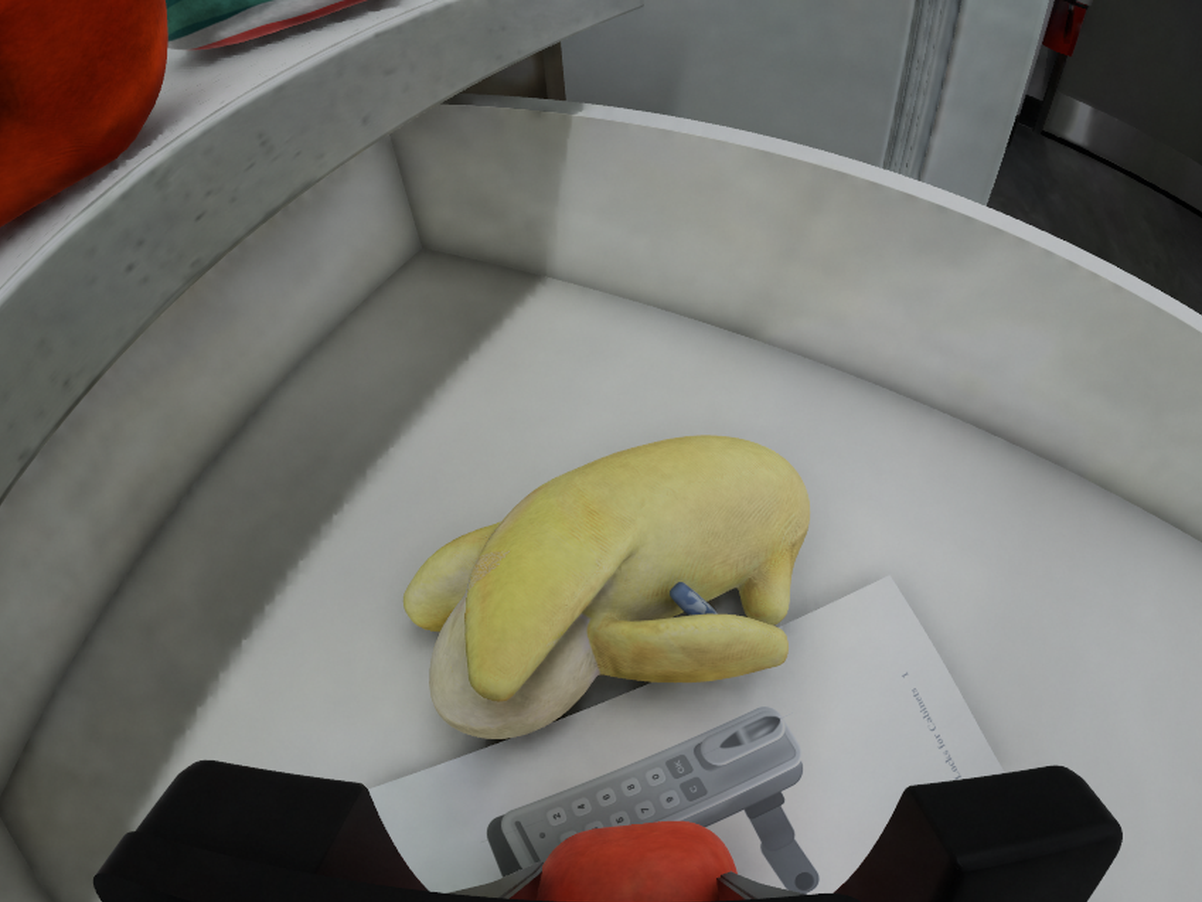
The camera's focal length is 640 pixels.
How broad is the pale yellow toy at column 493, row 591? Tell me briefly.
Just about 60 millimetres.

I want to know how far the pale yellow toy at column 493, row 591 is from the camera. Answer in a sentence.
The depth is 142 millimetres.

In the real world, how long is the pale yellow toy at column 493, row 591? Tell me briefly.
113 millimetres, roughly.

